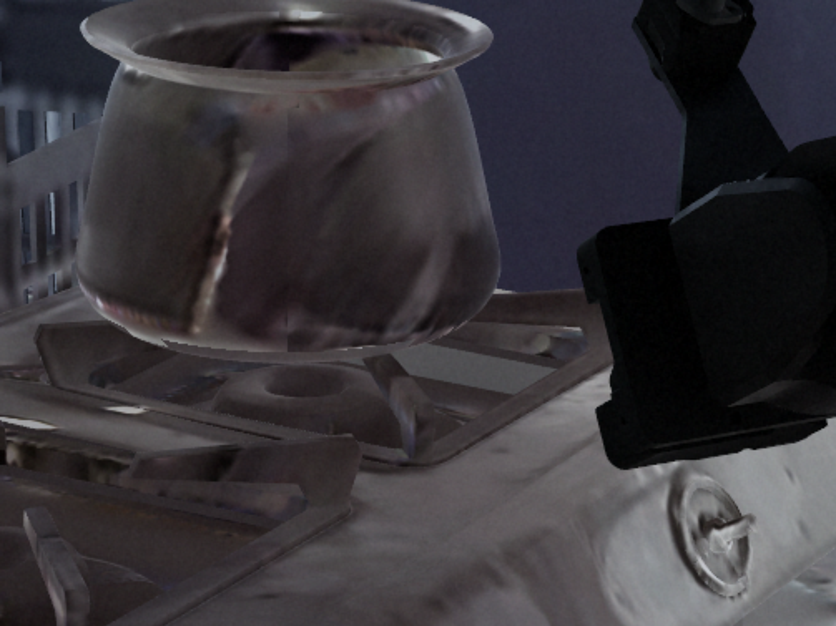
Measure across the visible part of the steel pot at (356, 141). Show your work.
Real size ≈ 16.1 cm
Edges: (89, 181), (484, 181)
Apparent size = 484 - 89 = 395 px
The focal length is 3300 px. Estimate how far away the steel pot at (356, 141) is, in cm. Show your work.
Depth = focal length · real size / apparent size = 3300 · 16.1 / 395 = 134.5 cm
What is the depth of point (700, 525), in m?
1.343
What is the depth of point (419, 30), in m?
1.399
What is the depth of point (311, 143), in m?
1.300
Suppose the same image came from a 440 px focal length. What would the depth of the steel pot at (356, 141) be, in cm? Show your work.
Depth = focal length · real size / apparent size = 440 · 16.1 / 395 = 17.9 cm
